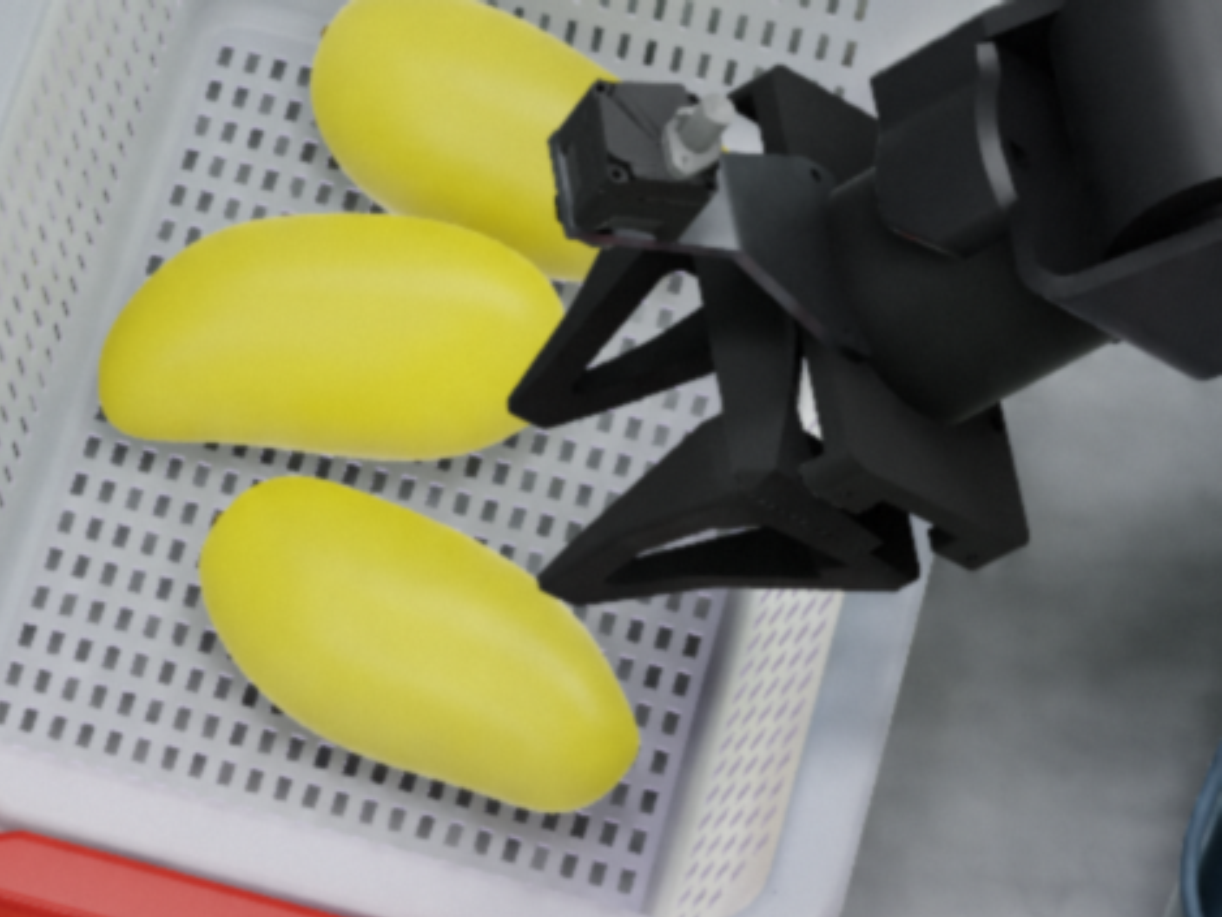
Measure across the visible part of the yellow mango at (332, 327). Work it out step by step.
Actual size: about 6.2 cm
Endpoints: (321, 452), (343, 214)
Apparent size = sqrt((343 - 321)^2 + (452 - 214)^2) = 239 px
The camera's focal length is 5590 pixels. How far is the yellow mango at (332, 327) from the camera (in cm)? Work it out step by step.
Depth = focal length * actual size / apparent size = 5590 * 6.2 / 239 = 145.0 cm
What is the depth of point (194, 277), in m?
1.445
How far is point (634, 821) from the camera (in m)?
1.424
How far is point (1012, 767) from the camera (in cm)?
143.6
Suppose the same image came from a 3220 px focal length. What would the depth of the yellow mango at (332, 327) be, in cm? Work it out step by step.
Depth = focal length * actual size / apparent size = 3220 * 6.2 / 239 = 83.5 cm
